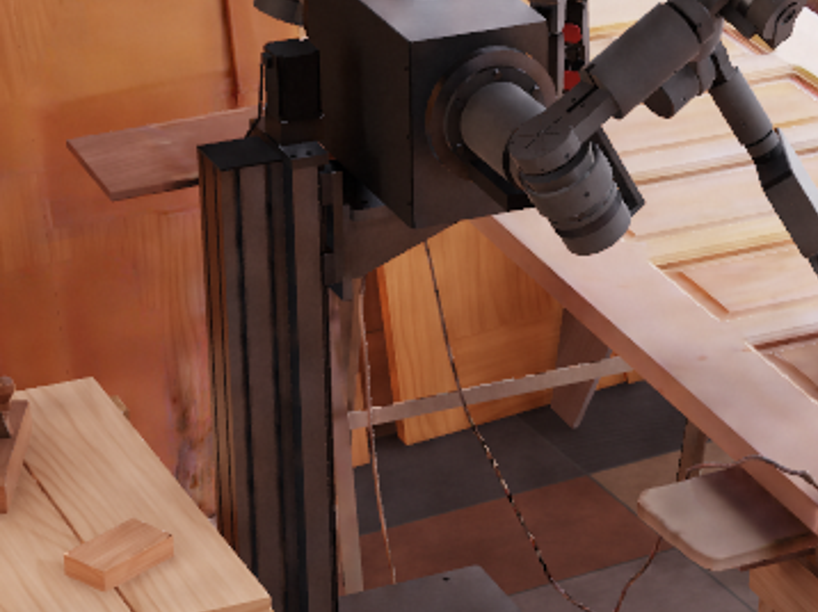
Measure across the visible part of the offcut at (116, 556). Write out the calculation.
True size ~ 12.9 cm
Edge pixels: (73, 578), (165, 532)
Size in pixels = sqrt((165 - 73)**2 + (578 - 532)**2) = 103 px
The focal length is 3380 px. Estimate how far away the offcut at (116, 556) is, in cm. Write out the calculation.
Distance from the camera = focal length * true size / size in pixels = 3380 * 12.9 / 103 = 423.3 cm
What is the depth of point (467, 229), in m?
6.044
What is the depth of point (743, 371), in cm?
430.0
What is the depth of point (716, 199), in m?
4.790
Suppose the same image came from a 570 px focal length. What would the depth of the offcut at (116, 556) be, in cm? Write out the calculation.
Distance from the camera = focal length * true size / size in pixels = 570 * 12.9 / 103 = 71.4 cm
